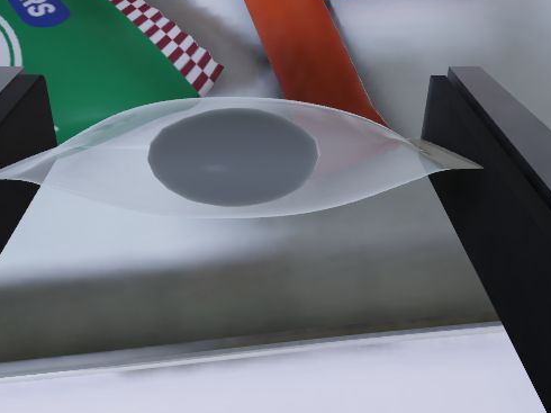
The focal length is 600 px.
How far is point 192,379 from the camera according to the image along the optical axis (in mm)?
166

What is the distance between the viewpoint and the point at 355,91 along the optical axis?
18.4 cm

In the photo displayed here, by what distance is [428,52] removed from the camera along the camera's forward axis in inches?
7.92

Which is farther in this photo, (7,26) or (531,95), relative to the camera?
(531,95)

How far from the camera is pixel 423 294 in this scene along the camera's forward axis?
0.178m

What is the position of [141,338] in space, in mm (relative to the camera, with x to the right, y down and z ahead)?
(-38, 37, 170)

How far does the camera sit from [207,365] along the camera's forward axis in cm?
16.7

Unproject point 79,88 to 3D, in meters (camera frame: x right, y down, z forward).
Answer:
(-0.052, -0.031, 0.156)

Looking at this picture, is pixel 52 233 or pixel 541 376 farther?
pixel 52 233

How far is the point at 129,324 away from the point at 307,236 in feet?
0.188

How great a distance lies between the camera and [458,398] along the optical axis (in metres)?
0.167

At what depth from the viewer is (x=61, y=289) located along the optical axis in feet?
0.568

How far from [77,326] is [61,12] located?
0.088 m

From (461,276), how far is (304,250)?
46 millimetres

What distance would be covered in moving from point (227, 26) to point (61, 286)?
3.93 inches

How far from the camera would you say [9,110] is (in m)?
0.067

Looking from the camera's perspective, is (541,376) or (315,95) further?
(315,95)
